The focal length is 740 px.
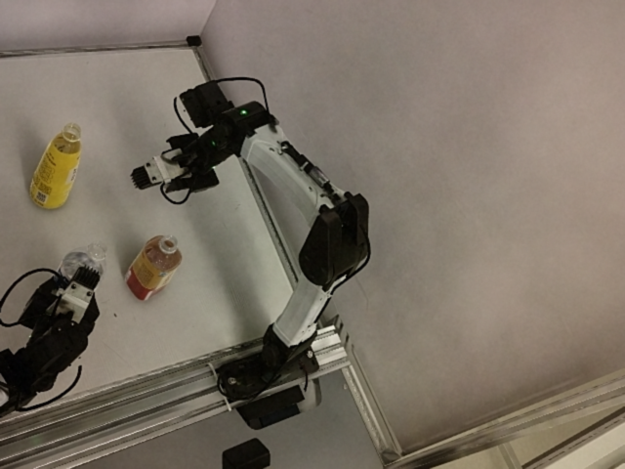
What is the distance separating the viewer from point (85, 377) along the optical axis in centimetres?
128.6

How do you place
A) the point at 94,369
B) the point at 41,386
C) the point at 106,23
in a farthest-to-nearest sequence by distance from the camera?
1. the point at 106,23
2. the point at 94,369
3. the point at 41,386

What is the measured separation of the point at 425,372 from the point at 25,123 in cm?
90.6

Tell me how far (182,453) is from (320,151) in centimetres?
62.3

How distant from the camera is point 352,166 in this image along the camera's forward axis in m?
1.399

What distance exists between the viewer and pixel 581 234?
1019mm

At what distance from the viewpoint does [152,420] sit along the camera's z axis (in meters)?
1.290

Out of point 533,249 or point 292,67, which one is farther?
point 292,67

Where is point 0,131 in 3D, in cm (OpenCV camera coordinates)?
(-59.9, -19.8, 142.5)

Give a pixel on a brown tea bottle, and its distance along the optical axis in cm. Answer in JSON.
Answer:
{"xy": [151, 276], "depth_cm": 130.7}

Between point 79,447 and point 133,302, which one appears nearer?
point 79,447

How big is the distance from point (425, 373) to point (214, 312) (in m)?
0.422

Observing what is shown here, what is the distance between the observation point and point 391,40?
124.2 centimetres

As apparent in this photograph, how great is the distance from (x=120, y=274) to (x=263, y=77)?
1.694 ft

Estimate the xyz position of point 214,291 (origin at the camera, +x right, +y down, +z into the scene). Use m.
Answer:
(-0.194, 0.113, 1.470)

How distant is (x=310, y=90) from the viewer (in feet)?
4.777

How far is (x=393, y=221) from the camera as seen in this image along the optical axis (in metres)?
1.336

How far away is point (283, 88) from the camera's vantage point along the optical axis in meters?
1.529

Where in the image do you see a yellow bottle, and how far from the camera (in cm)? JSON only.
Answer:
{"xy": [62, 172], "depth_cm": 129.9}
